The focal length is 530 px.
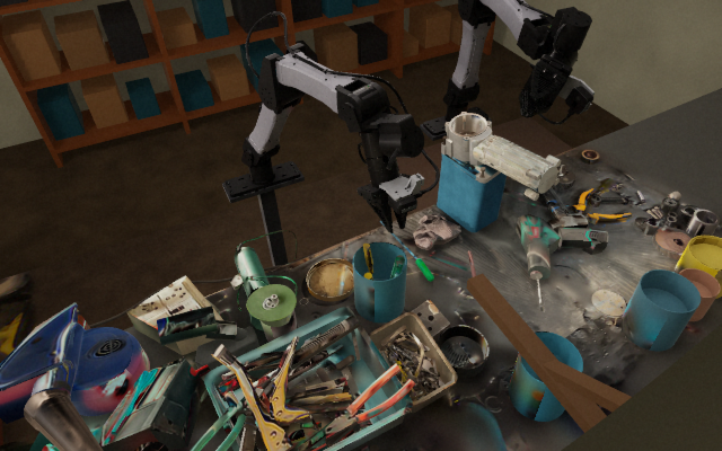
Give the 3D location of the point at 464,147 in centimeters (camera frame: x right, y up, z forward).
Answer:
(23.0, 17.5, 118.9)

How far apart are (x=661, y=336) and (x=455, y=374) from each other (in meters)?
0.404

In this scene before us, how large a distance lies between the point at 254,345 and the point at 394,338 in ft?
0.905

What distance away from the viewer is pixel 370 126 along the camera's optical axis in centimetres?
94.9

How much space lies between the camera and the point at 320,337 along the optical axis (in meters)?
0.985

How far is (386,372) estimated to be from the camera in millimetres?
934

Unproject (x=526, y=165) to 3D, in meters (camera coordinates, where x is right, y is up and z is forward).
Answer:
(0.339, 0.124, 1.093)

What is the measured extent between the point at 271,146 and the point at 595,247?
799 millimetres

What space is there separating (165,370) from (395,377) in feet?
1.363

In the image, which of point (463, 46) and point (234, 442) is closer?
point (234, 442)

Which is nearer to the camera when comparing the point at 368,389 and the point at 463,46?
the point at 368,389

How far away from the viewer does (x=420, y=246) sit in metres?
1.233

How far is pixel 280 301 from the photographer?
3.424 feet

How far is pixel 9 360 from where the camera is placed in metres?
0.891

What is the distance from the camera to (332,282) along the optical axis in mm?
1188

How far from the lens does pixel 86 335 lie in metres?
1.004

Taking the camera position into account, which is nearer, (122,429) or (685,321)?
(122,429)
